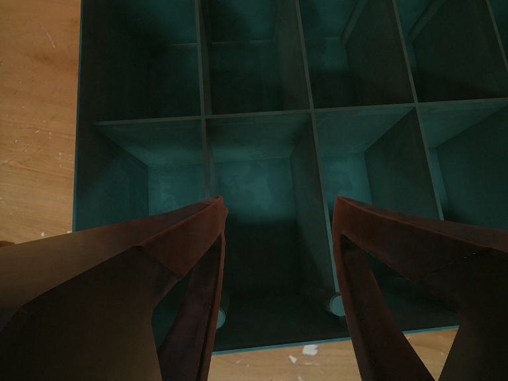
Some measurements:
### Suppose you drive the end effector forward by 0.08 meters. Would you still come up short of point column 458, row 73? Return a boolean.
True

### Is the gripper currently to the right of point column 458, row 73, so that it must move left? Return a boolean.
False

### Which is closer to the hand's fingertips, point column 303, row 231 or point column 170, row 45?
Point column 303, row 231.

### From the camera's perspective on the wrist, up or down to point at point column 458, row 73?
Up.

